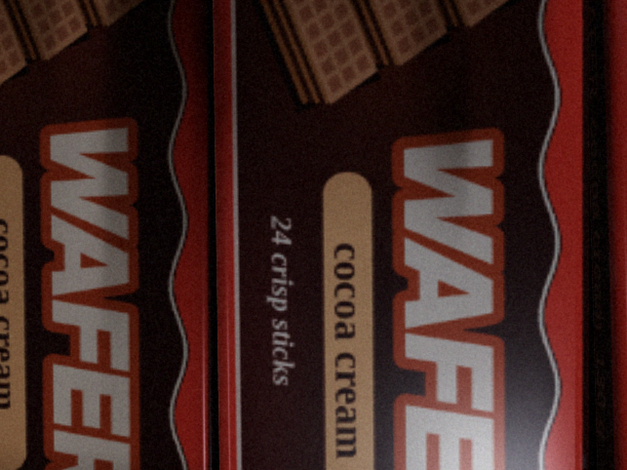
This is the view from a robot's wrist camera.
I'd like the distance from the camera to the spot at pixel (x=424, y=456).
About 20.4 cm.
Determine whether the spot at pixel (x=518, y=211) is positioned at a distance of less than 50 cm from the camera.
Yes.
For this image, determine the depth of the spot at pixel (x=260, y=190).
About 20.2 cm.
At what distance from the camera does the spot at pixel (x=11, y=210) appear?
About 22.5 cm.
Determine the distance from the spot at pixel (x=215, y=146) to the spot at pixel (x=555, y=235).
About 8.0 cm.
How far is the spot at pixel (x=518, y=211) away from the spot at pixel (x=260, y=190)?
About 5.8 cm.
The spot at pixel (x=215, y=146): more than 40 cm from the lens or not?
No.
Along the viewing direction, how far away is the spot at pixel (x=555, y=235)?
About 20.1 cm.
